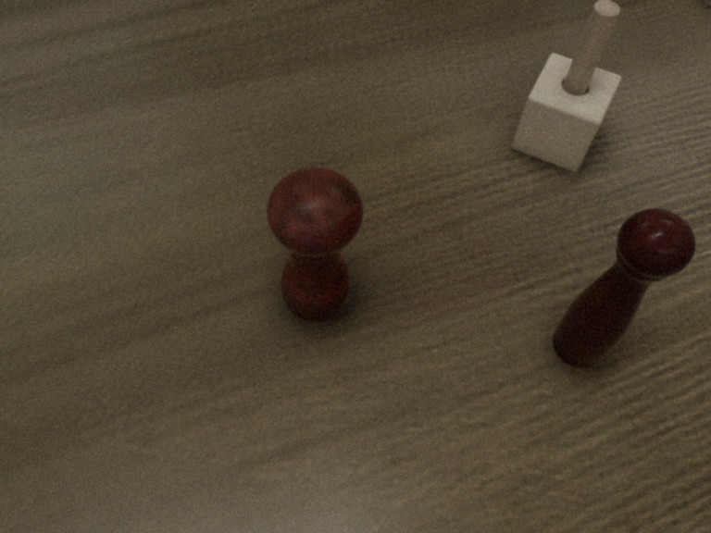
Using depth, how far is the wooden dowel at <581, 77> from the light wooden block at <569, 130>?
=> 20 mm.
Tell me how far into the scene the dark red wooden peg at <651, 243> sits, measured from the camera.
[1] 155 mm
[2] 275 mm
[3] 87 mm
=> [1] 155 mm
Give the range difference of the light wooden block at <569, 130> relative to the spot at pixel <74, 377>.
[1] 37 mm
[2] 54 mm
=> [1] 37 mm
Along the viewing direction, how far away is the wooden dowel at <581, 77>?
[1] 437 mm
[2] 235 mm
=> [2] 235 mm
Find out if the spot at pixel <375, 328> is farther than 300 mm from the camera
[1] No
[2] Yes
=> [1] No
